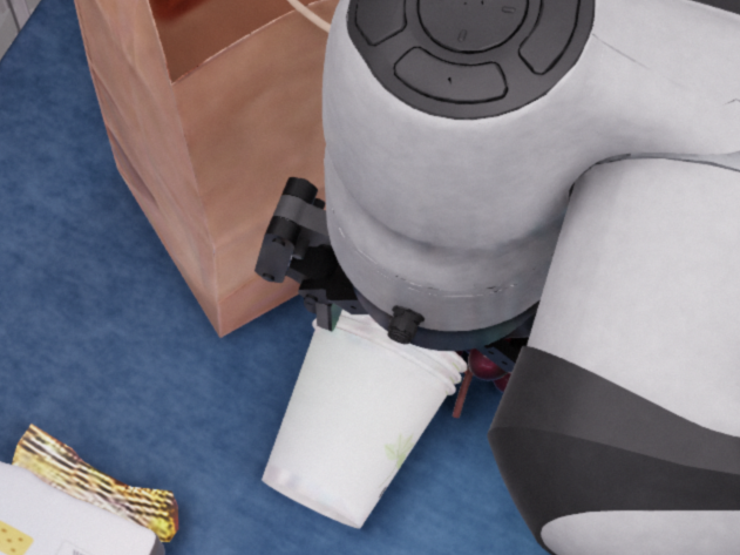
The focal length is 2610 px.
What depth does the camera see the white paper cup seen at (350,435) at? Roughly is fine. Reply in plain English.
Answer:
1.2 metres from the camera.
Seen from the camera, which is farther off, the point at (420,439) or the point at (588,116)? Reply in plain English.
Answer:
The point at (420,439) is more distant.
Check whether the distance from the camera to the point at (187,508) exceeds 3 metres. (Y/N)
Answer:
N
Work out how far the point at (204,458) is from the white paper cup seen at (350,435). Roughly is fine. Reply in plain English.
Answer:
It's about 0.1 metres.
What is the depth value of the point at (147,156)? Roughly is fine. Reply in plain English.
Answer:
That's 1.2 metres.
If you measured straight from the point at (588,116) to the point at (256,238) with a ruler, what would you get? Roughly is fine. Reply in plain English.
Answer:
Somewhere around 0.5 metres.
Depth reading at the point at (256,75)? Roughly is fine. Reply in plain English.
Answer:
Approximately 1.1 metres.
Can you tell if the point at (204,458) is more than 3 metres away from the camera? (Y/N)
Answer:
N
